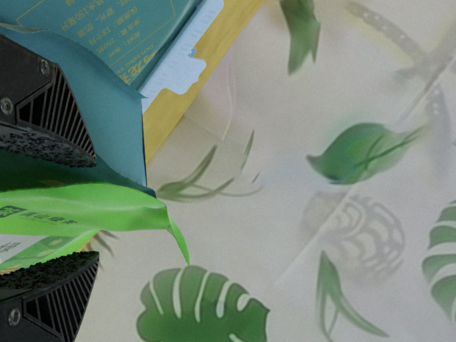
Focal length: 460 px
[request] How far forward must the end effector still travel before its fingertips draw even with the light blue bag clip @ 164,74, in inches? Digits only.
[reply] 7.7
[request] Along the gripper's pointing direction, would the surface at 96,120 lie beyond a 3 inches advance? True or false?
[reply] False
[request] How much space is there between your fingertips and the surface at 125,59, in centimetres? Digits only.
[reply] 16.0
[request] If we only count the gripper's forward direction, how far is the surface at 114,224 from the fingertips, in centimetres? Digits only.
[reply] 6.7
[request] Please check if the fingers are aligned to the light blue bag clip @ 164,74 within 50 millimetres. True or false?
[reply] False
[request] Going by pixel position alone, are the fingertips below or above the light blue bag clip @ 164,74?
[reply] Below
